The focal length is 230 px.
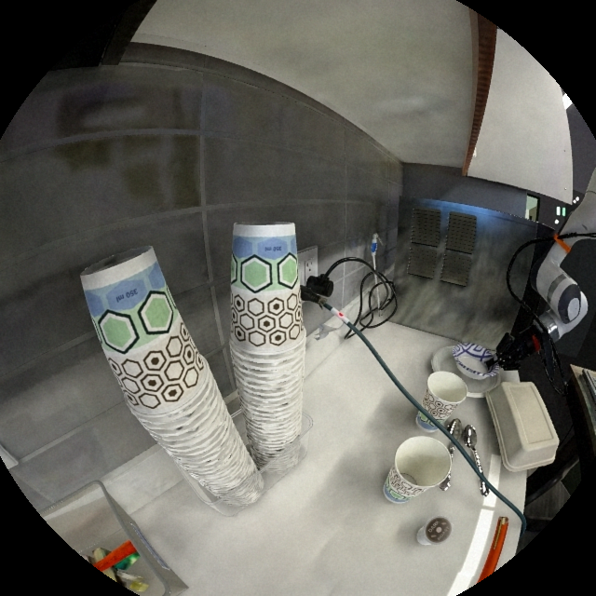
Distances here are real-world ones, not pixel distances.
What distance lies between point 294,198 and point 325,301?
19.6 centimetres

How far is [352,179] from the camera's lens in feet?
1.83

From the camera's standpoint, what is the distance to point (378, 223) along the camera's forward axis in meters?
0.79

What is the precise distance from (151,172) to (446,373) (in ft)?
1.91

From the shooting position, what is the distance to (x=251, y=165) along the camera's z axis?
303 mm

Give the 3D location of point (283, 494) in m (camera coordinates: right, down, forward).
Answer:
(-0.024, 0.328, 0.289)

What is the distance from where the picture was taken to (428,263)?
2.137ft

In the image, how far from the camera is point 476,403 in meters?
0.41

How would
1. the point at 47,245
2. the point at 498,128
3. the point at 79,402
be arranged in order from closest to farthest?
the point at 47,245
the point at 79,402
the point at 498,128

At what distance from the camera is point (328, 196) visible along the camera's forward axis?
1.588ft

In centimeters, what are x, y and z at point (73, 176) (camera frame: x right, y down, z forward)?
(-21.7, -11.7, 12.6)

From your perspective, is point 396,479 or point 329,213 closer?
point 396,479

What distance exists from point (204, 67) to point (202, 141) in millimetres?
119

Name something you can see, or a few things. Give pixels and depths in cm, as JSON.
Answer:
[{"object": "paper cup", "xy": [450, 387], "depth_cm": 38.5}, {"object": "small coffee pod", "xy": [435, 522], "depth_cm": 17.7}, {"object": "beige takeout container", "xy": [507, 407], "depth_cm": 30.8}, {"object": "blue patterned bowl", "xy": [474, 358], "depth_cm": 53.0}]

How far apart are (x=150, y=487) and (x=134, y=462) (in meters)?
0.07

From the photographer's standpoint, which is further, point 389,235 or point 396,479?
point 389,235

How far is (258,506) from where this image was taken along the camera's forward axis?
0.877 ft

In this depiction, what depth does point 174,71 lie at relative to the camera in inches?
6.14
